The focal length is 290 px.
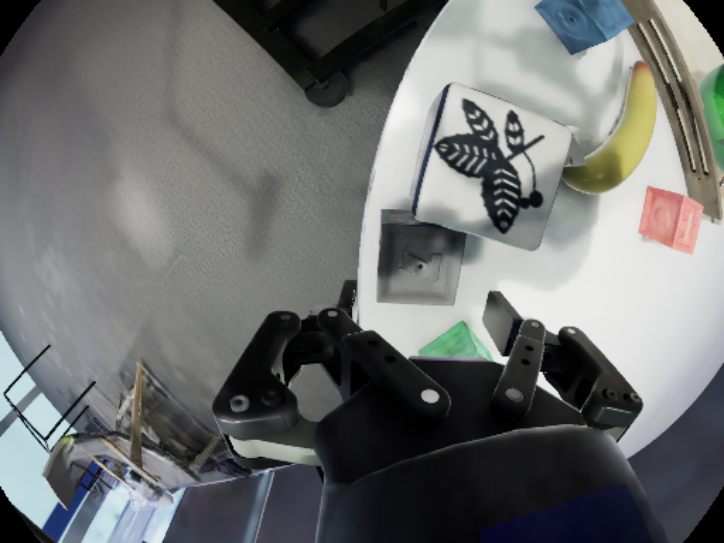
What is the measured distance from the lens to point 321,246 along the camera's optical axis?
1.013 meters

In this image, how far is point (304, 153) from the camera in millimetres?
893

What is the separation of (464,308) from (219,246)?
3.344 feet

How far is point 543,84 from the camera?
172 mm

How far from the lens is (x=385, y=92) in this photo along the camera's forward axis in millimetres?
807

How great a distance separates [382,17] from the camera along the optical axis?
60.9cm

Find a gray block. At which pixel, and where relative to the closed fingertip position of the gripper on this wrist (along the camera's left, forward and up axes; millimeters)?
[426, 273], offset (-7, 16, 11)

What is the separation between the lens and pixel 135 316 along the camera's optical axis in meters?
1.196

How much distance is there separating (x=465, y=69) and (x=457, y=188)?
0.124m

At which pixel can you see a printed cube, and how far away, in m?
[478, 164], 0.132 m

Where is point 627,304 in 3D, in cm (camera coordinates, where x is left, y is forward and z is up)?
(-31.5, 24.1, -4.0)

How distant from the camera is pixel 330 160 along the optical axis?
900mm

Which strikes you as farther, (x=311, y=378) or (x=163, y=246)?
(x=311, y=378)

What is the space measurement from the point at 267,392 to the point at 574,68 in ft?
1.025

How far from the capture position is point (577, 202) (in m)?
0.207

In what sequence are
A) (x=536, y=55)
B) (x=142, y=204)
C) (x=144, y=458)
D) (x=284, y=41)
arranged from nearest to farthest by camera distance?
(x=536, y=55) < (x=284, y=41) < (x=142, y=204) < (x=144, y=458)

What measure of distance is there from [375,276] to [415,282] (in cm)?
5.9

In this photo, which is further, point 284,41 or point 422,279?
point 284,41

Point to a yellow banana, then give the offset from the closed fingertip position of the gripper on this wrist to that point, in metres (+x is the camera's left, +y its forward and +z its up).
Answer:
(621, 146), offset (-0.181, -0.013, 0.117)

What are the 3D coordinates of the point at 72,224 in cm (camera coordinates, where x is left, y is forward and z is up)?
(159.9, 101.6, 26.2)
